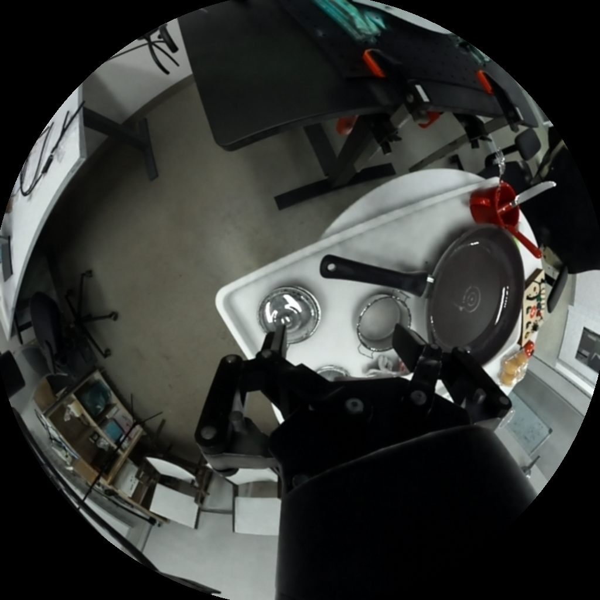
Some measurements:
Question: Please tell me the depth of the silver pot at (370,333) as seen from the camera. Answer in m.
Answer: Roughly 0.37 metres

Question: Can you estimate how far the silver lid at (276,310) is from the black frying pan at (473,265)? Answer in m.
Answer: Roughly 0.40 metres

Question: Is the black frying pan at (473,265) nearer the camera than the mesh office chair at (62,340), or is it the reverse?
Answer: The black frying pan

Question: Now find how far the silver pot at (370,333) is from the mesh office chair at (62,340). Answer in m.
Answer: Roughly 1.58 metres

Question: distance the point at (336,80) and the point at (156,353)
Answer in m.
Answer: Roughly 1.62 metres

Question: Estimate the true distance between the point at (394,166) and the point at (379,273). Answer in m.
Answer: Roughly 1.04 metres

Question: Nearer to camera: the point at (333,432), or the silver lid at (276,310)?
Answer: The point at (333,432)

